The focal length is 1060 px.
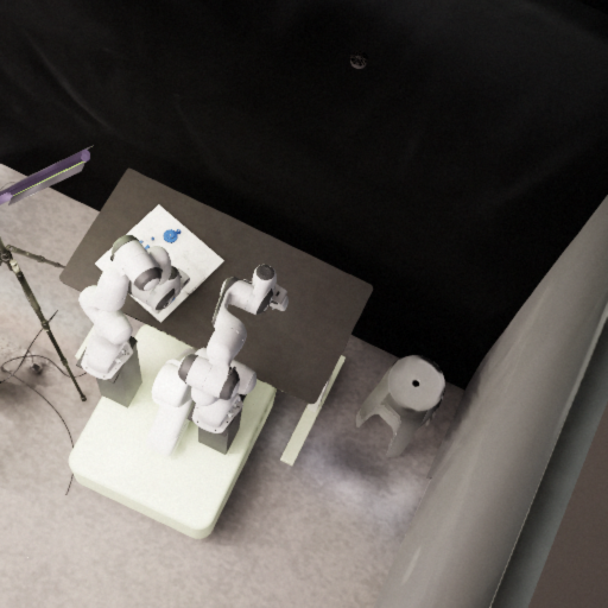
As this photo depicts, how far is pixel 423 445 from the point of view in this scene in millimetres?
5275

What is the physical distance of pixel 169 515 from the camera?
4.708 meters

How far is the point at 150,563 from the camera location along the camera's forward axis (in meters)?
4.940

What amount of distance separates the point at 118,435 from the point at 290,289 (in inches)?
42.33

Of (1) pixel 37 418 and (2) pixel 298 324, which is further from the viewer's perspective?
(1) pixel 37 418

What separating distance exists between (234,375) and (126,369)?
99.0cm

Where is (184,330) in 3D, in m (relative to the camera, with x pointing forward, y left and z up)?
(4.379, 0.494, -0.111)

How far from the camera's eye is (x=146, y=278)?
3.718 m

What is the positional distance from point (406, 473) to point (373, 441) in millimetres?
226

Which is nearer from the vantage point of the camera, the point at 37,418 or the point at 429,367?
the point at 429,367

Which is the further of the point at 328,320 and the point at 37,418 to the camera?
the point at 37,418

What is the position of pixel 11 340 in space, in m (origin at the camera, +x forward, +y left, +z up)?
(5.274, 1.460, -0.181)

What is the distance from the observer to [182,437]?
481.6 centimetres

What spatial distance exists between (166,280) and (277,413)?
4.933 feet

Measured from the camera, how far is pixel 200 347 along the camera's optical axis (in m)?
4.359

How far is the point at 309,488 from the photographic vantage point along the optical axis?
5142 millimetres

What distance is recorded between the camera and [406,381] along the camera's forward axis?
4.691m
